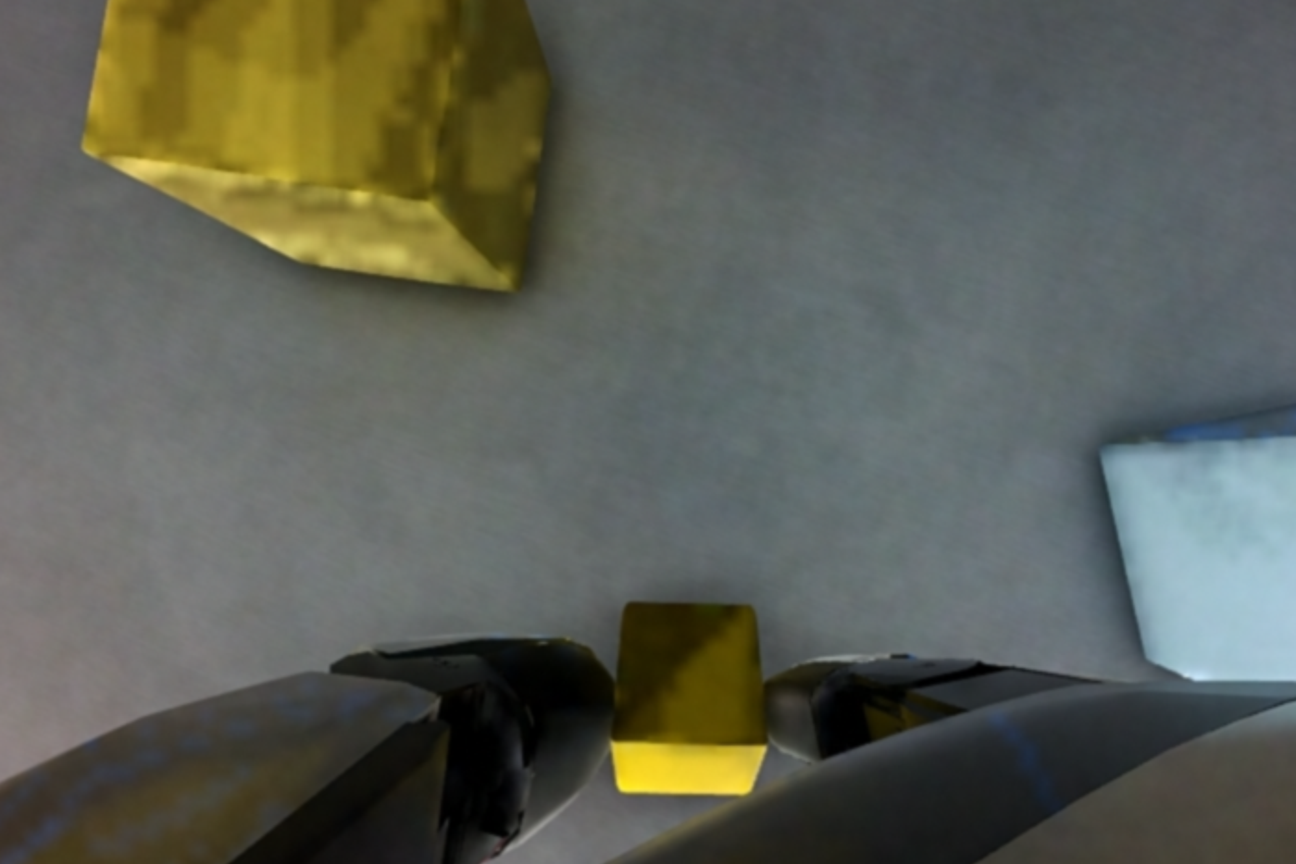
estimated width of the small yellow block located at column 691, row 724 (centimeters) = 2.8
distance the large yellow cube block located at column 278, row 73 to the small yellow block located at column 691, row 724 (centimeters) = 13.5
